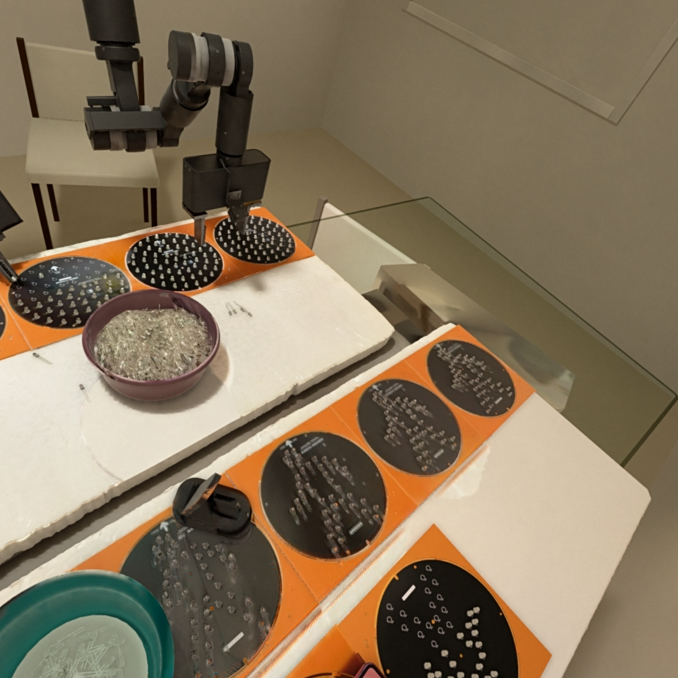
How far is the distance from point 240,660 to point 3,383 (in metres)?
0.503

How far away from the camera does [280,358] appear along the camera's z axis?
824mm

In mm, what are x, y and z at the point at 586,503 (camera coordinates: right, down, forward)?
(418, 278, 766)

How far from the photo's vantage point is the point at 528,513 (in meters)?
0.723

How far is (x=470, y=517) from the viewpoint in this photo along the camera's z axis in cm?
68.9

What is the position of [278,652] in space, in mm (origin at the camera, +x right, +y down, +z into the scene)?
(-68, 354, 512)

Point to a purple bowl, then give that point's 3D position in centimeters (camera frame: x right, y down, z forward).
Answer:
[91,324], at (-37.4, -2.2, 67.4)

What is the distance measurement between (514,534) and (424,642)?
0.223 m

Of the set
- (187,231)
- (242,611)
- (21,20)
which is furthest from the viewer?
(21,20)

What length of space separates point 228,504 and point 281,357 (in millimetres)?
298

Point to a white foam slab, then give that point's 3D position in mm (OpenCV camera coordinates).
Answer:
[532,493], at (320, 256, 750)

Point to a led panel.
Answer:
(379, 418)

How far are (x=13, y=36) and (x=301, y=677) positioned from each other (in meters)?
2.695

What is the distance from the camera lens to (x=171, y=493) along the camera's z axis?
1.950ft

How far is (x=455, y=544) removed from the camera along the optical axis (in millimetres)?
655

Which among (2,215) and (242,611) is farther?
(2,215)

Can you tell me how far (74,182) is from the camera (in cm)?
158.3

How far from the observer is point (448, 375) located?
2.881 feet

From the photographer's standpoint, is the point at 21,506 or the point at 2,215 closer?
the point at 21,506

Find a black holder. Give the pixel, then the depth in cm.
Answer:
(189, 502), 57.8 cm

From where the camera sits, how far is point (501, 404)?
34.04 inches
